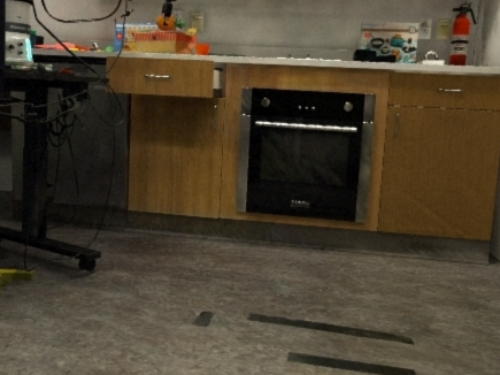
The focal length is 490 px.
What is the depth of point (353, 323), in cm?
158.1
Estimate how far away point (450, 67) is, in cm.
212.5
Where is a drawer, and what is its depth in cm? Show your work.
Position in the image: (405, 92)
Opposite edges: (447, 107), (448, 74)
Span in the image = √((448 - 447)² + (107 - 74)²) = 33 px
Real span ≈ 14.3 cm
Depth = focal length · real span / span in the image = 490 · 14.3 / 33 = 212.3 cm
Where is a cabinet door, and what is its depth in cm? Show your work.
Position in the image: (160, 176)
Opposite edges: (129, 153), (221, 158)
Span in the image = √((221 - 129)² + (158 - 153)²) = 92 px
Real span ≈ 45.0 cm
Depth = focal length · real span / span in the image = 490 · 45.0 / 92 = 239.7 cm
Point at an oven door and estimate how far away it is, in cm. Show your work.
Position in the image: (307, 180)
Opposite edges: (237, 162), (369, 172)
Span in the image = √((369 - 237)² + (172 - 162)²) = 132 px
Real span ≈ 59.9 cm
Depth = focal length · real span / span in the image = 490 · 59.9 / 132 = 222.4 cm
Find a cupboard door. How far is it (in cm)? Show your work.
Position in the image: (428, 189)
Opposite edges: (435, 235), (446, 108)
Span in the image = √((446 - 435)² + (235 - 108)²) = 127 px
Real span ≈ 57.2 cm
Depth = focal length · real span / span in the image = 490 · 57.2 / 127 = 220.7 cm
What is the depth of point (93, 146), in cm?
238.5
